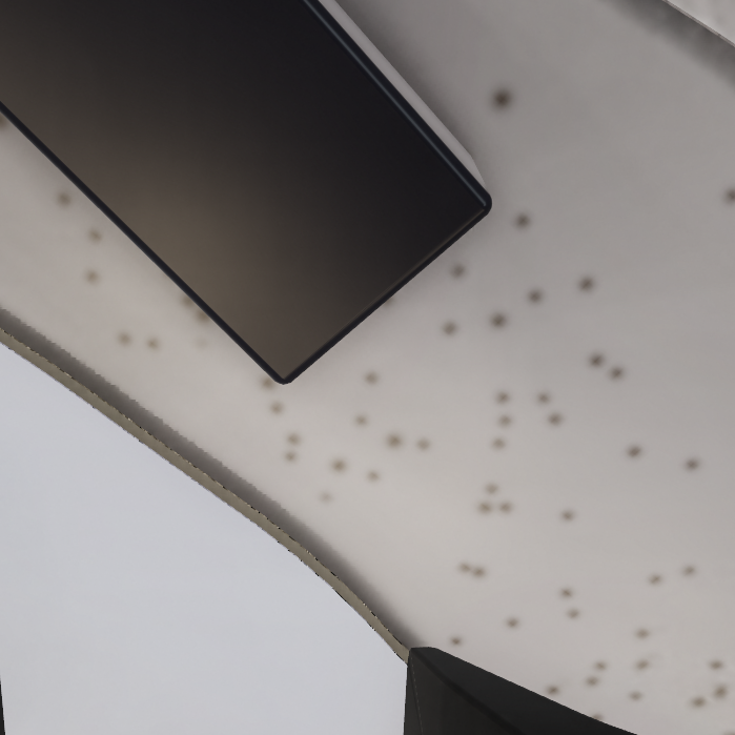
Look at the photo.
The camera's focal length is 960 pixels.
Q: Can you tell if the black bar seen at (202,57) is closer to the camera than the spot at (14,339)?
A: Yep.
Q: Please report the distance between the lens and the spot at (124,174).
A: Approx. 0.111 metres.
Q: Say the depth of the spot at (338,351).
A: Approx. 0.148 metres.
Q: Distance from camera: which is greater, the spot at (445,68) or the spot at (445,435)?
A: The spot at (445,435).
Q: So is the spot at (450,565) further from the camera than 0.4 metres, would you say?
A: Nope.
